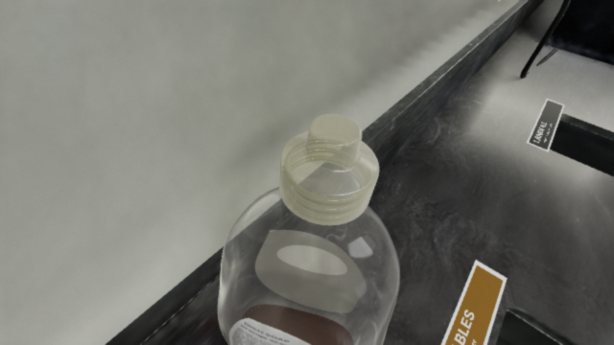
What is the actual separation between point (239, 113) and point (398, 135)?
266mm

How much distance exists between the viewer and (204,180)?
15.1cm

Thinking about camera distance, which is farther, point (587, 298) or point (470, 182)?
point (470, 182)

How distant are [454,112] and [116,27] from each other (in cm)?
54.1

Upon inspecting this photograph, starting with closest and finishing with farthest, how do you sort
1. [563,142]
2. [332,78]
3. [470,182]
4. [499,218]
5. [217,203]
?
[217,203] < [332,78] < [499,218] < [470,182] < [563,142]

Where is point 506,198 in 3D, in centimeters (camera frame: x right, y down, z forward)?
(25.3, 3.3, 39.2)

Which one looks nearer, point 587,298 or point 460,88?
point 587,298

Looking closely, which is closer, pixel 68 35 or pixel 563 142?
pixel 68 35

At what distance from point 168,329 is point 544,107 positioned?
682mm

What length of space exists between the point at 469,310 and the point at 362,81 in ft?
0.750

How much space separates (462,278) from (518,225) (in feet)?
0.382

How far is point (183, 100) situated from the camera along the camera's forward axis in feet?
0.385

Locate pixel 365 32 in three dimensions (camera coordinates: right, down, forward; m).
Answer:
(0.038, -0.093, 0.204)

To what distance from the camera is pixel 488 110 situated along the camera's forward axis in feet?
1.787

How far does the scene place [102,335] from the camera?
148mm

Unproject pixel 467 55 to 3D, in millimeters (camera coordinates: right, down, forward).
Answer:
(242, -177, 465)

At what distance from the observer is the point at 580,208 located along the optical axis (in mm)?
392

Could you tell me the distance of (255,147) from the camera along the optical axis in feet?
0.559

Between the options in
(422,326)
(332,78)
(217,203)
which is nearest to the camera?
(217,203)

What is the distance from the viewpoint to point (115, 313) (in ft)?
0.485

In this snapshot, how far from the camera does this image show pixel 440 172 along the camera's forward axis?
41.8cm

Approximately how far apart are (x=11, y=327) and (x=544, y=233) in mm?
454

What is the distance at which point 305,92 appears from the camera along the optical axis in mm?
183
